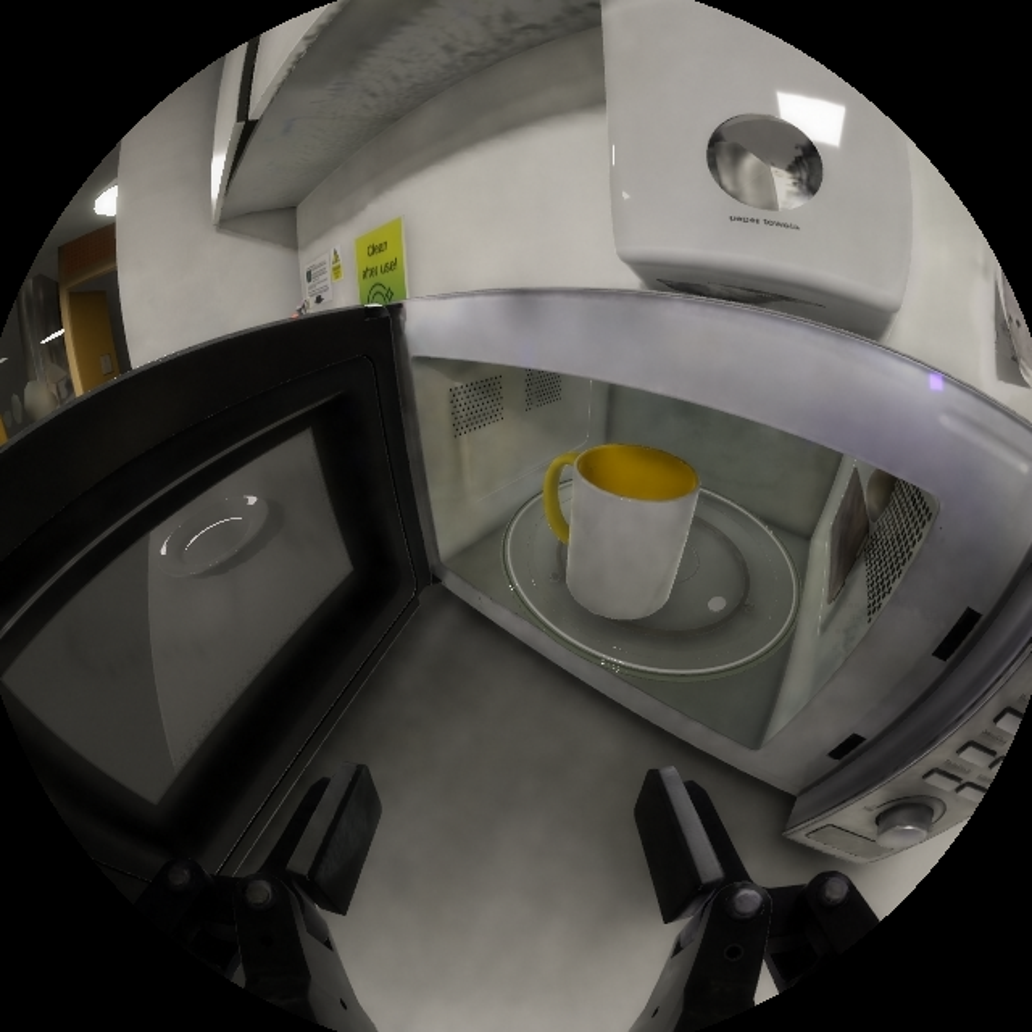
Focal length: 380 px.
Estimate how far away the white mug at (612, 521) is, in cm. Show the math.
Actual size ≈ 12.1 cm
Edges: (590, 610), (632, 445)
Size in pixels = √((632 - 590)² + (610 - 445)²) = 170 px
Depth = focal length × actual size / size in pixels = 380 × 12.1 / 170 = 27.0 cm
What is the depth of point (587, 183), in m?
0.31
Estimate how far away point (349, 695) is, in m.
0.23
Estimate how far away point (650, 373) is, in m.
0.13
